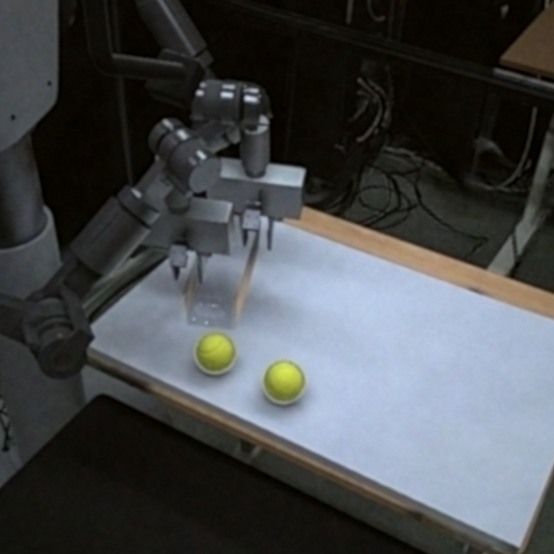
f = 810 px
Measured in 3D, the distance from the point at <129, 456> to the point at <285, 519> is 1 ft.
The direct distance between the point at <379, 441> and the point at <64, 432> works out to 2 ft.
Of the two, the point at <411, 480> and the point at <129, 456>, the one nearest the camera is the point at <411, 480>.
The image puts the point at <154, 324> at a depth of 5 ft.
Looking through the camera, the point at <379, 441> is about 4 ft away.
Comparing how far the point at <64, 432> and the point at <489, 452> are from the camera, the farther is the point at <64, 432>.
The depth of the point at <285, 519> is 4 ft.
